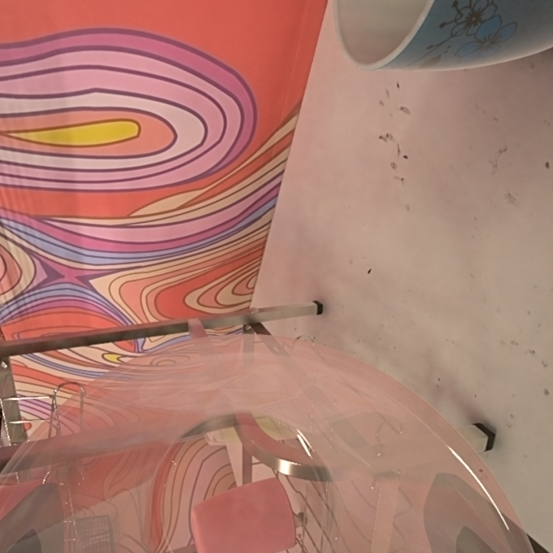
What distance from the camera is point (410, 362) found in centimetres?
35.5

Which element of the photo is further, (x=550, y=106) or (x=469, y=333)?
(x=469, y=333)

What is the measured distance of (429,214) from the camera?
1.060 feet

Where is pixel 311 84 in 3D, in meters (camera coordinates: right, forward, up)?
(0.034, 0.463, 0.195)

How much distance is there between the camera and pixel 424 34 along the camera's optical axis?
179mm

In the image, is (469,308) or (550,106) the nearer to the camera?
(550,106)

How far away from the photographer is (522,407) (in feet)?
0.872

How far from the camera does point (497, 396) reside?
282 mm

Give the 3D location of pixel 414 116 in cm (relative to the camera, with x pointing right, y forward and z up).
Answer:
(9.8, 33.0, 11.4)

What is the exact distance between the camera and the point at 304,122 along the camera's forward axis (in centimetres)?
48.5

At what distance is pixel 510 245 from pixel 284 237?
1.059 ft

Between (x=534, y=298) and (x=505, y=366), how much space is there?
0.047 metres

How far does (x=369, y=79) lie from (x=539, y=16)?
0.633 ft

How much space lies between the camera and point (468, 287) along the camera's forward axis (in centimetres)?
29.6

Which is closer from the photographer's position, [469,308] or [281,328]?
[469,308]

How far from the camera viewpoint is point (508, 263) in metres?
0.268

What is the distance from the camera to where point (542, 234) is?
24.8 cm

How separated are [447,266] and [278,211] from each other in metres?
0.294

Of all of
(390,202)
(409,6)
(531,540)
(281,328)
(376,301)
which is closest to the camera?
(531,540)

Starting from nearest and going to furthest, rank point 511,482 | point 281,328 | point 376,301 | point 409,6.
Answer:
point 409,6 < point 511,482 < point 376,301 < point 281,328

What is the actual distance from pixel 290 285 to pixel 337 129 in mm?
204

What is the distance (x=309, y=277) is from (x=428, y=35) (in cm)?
34.1

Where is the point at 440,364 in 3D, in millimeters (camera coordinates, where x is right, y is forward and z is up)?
(117, 325, -65)
